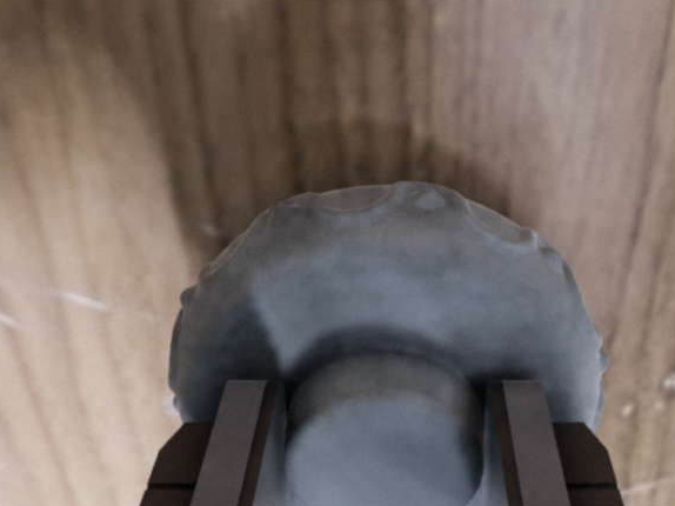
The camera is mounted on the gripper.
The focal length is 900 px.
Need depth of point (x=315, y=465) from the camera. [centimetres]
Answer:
11.4 cm
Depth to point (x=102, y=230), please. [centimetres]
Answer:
15.5 cm
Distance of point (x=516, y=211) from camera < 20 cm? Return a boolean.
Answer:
True
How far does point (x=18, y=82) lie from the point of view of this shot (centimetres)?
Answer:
14.2 cm
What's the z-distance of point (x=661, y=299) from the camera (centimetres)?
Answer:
15.6 cm
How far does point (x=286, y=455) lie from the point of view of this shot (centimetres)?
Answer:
11.4 cm
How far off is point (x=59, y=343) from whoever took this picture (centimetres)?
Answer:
16.9 cm
